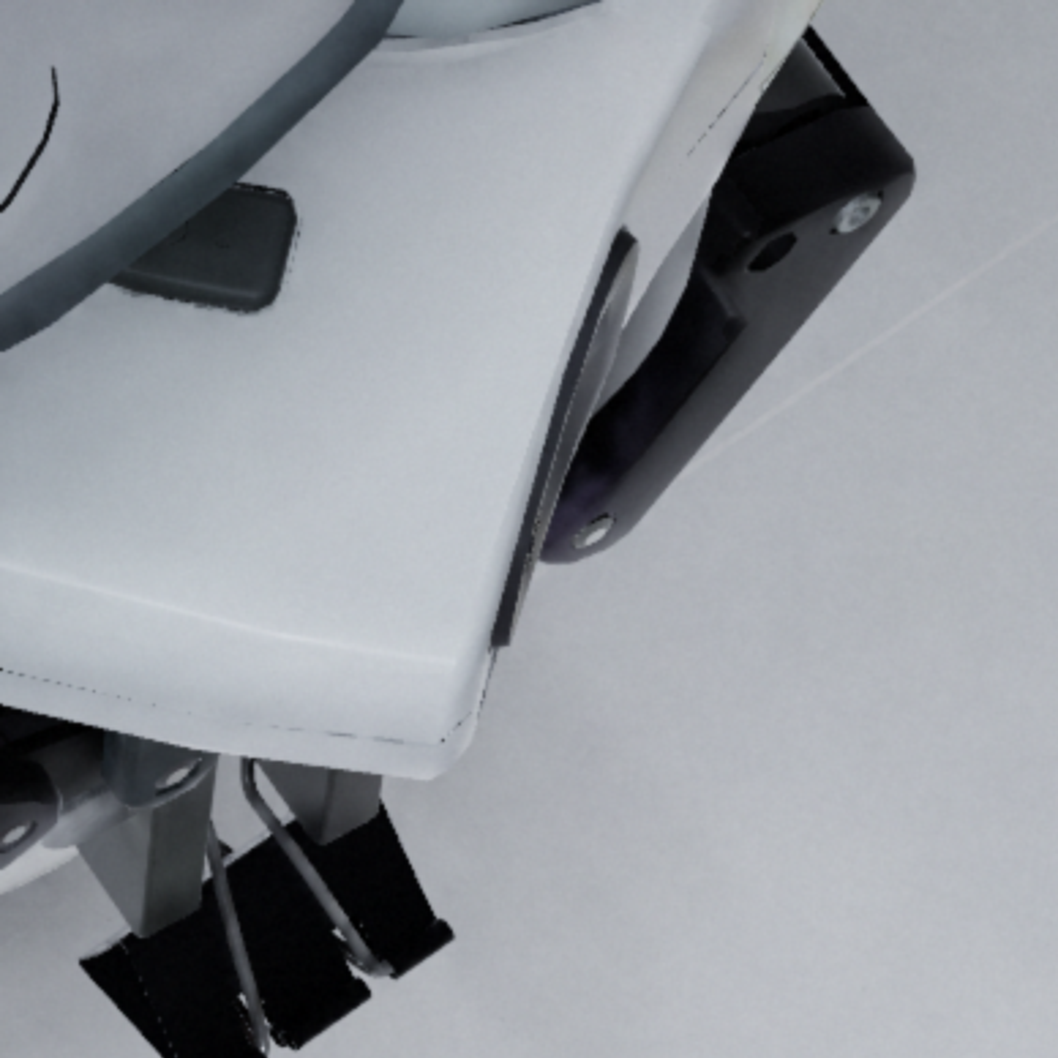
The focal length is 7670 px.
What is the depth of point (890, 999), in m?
0.929
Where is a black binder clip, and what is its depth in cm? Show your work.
Location: (222, 1045)
Opposite edges: (120, 1008), (389, 818)
Apparent size = √((389 - 120)² + (1008 - 818)²) = 329 px
Real size ≈ 3.4 cm
Depth = focal length · real size / apparent size = 7670 · 3.4 / 329 = 79.3 cm
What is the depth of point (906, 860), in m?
0.938
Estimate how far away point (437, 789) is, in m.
0.933
